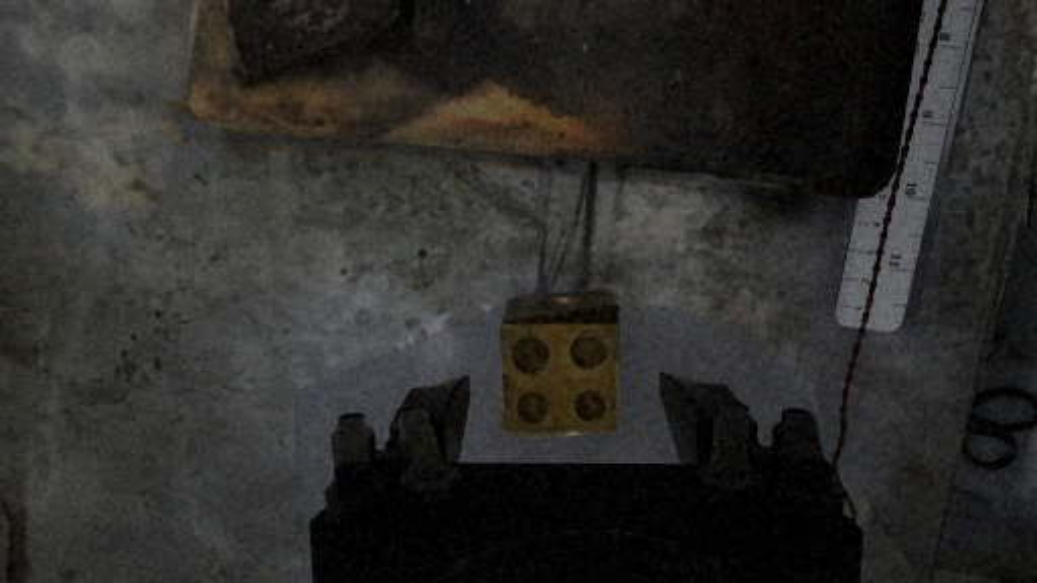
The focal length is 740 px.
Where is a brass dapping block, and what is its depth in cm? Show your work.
Location: (539, 401)
Edges: (560, 291), (560, 436)
Apparent size = 436 - 291 = 145 px
True size ≈ 5.1 cm
Distance from the camera = focal length · true size / apparent size = 740 · 5.1 / 145 = 26.0 cm
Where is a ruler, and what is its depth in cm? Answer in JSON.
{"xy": [892, 286], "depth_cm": 26.4}
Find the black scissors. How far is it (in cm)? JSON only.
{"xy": [1001, 428], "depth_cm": 52.2}
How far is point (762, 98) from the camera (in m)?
0.23
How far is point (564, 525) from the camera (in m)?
0.12
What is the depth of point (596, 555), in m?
0.09
